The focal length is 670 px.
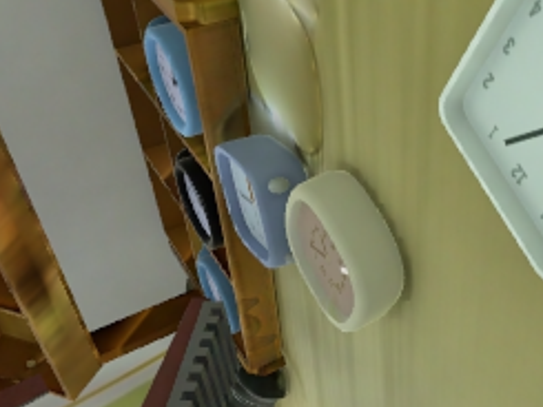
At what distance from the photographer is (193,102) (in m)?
0.533

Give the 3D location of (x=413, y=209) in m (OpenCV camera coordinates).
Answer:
(0.077, 0.003, 0.354)

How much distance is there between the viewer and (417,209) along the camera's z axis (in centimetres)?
35.0

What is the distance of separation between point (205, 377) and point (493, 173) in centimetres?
14.1

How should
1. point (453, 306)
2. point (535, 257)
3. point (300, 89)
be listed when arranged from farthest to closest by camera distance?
point (300, 89) > point (453, 306) > point (535, 257)

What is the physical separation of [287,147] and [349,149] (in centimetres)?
10.3

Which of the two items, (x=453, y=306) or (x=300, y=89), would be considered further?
(x=300, y=89)

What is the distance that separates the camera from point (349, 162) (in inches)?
16.13

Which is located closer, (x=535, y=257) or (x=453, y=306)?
(x=535, y=257)

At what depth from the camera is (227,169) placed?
53.8 cm

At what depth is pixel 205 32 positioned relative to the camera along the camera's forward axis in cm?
49.0

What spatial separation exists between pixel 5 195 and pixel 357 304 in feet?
1.092

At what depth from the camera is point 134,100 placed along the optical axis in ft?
2.582

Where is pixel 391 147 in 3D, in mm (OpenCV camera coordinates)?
(64, -30, 353)

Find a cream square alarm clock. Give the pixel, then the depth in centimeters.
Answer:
(324, 239), 39.3 centimeters

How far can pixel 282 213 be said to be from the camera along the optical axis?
47.9cm

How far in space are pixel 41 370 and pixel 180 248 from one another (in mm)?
210

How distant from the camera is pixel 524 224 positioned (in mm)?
220
